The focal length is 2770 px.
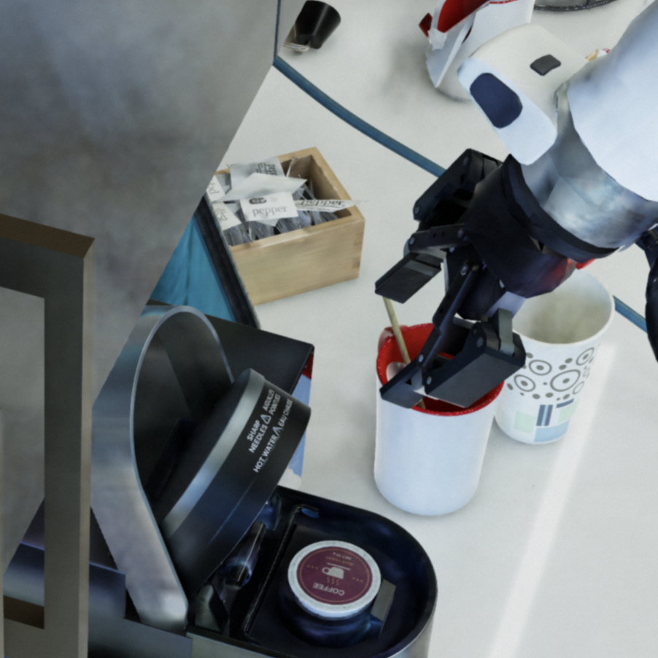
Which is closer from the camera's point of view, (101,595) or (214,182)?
(101,595)

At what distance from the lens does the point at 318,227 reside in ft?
6.814

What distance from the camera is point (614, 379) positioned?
2.073 meters

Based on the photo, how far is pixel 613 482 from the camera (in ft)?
6.556

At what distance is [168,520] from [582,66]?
1.070ft

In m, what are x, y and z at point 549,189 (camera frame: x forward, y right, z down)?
(1.438, 0.114, -0.072)

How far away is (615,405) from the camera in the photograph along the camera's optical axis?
2.054 meters

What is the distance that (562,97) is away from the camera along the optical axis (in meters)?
1.437

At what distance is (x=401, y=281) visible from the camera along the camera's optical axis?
1.602 metres

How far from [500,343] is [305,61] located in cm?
86.6

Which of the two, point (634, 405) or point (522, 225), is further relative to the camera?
point (634, 405)

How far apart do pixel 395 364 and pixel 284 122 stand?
45.9 centimetres

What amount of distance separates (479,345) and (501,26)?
0.790 meters

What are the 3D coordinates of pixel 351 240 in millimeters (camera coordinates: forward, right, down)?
(2096, 17, -67)

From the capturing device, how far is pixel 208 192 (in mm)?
2071

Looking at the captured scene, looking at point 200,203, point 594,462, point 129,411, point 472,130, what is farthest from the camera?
point 472,130

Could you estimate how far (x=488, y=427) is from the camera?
1.919 meters

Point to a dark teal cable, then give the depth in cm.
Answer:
(333,105), 202.5 cm
